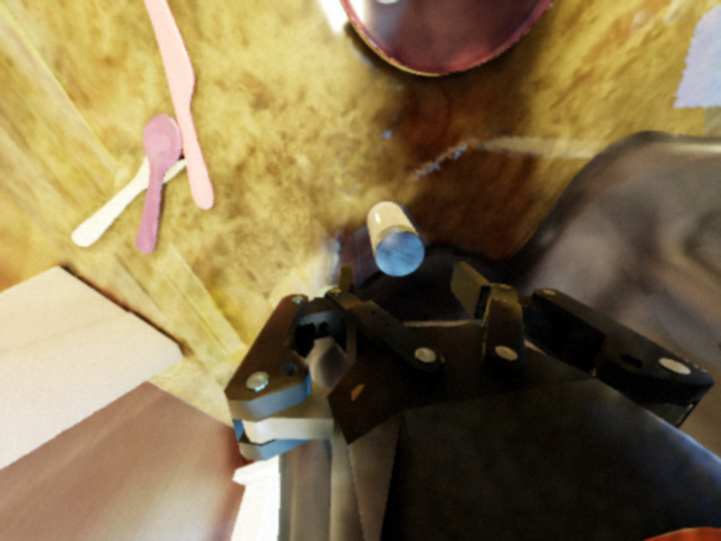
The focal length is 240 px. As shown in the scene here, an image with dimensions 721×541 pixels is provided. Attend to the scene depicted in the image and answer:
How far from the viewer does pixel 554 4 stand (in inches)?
7.76

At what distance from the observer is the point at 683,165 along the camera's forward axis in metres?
0.234

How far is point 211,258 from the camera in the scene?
298mm

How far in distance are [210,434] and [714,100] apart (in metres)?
0.821

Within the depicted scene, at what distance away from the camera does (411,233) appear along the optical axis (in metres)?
0.194

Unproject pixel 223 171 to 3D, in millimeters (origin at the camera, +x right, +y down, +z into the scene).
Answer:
(-142, -103, 248)

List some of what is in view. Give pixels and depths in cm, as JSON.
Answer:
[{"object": "purple utensil", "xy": [171, 144], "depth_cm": 22.7}, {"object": "coral pink knife", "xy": [169, 35], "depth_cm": 19.1}, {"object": "pale yellow utensil", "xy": [102, 224], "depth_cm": 26.5}, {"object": "seasoning container", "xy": [385, 214], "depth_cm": 23.2}]

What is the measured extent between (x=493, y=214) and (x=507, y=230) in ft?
0.102

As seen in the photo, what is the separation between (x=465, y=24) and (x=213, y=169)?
0.862 ft

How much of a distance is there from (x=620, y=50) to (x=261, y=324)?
0.491 meters

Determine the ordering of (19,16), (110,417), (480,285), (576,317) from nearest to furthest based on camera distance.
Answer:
1. (576,317)
2. (480,285)
3. (19,16)
4. (110,417)

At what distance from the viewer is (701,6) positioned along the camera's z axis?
202 mm

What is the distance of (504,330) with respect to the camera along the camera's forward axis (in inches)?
3.30

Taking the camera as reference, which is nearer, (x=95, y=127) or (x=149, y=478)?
(x=95, y=127)

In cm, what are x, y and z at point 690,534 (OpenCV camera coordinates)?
(3.0, 2.4, 2.2)

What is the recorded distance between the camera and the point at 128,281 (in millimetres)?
308

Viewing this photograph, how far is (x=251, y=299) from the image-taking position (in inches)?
13.09

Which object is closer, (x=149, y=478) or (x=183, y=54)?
(x=183, y=54)
